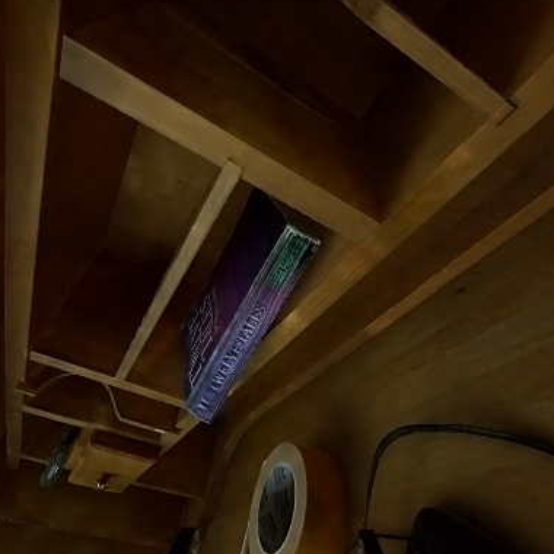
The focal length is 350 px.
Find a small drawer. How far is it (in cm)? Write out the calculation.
Position in the image: (98, 467)
Edges: (80, 454), (143, 472)
Size in pixels = √((143 - 80)² + (472 - 454)²) = 66 px
Actual size ≈ 8.2 cm
Depth = focal length · actual size / size in pixels = 350 · 8.2 / 66 = 43.5 cm
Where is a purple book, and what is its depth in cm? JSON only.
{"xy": [285, 250], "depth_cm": 22.4}
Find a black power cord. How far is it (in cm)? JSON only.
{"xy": [455, 429], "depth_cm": 25.2}
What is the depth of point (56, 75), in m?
0.14
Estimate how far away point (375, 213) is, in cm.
18.1
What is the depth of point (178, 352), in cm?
36.8
